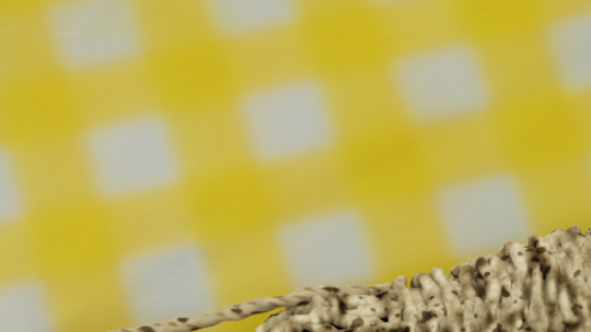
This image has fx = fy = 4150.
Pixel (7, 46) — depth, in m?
around 1.42 meters
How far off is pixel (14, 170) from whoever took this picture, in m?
around 1.39 meters
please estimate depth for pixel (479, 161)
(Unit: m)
around 1.39 meters
